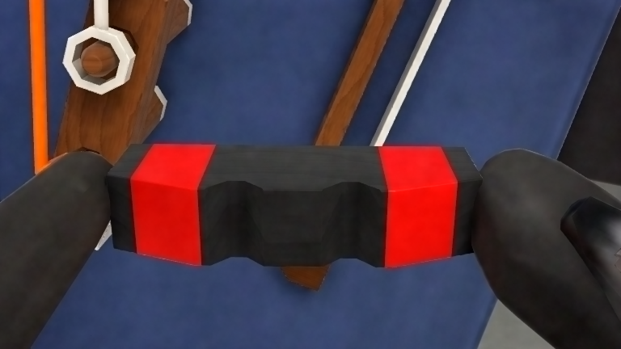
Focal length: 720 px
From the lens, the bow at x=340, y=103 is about 26.8 cm away.
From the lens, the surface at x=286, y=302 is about 31.1 cm away.
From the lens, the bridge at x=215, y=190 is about 9.9 cm away.
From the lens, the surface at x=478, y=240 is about 10.2 cm away.
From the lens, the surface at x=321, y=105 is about 27.9 cm away.
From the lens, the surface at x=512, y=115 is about 27.8 cm away.
